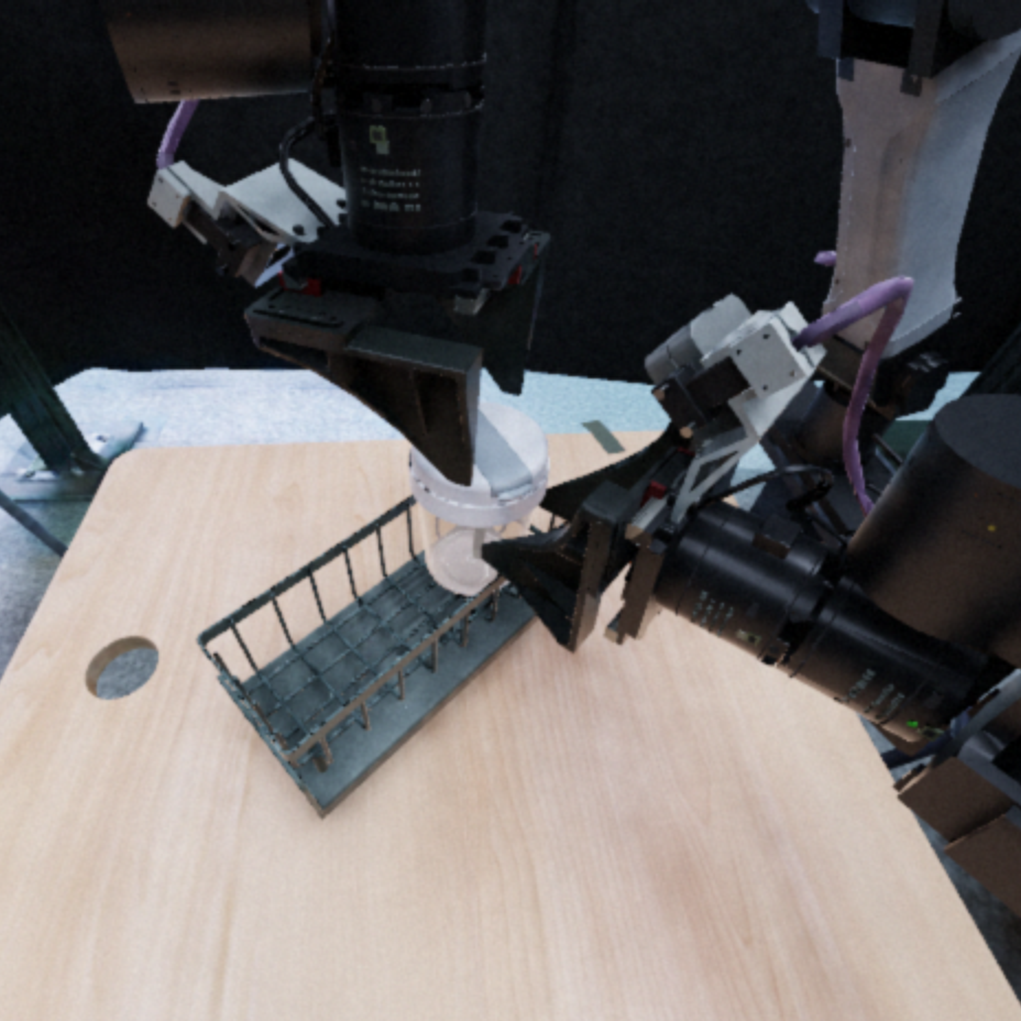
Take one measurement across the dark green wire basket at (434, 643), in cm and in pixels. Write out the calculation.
True size ≈ 13.1 cm
Edge pixels: (312, 561), (430, 719)
Size in the image = sqrt((430 - 312)^2 + (719 - 561)^2) = 197 px
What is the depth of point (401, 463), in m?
0.552
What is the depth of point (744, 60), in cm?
93.9
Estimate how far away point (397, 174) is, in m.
0.211
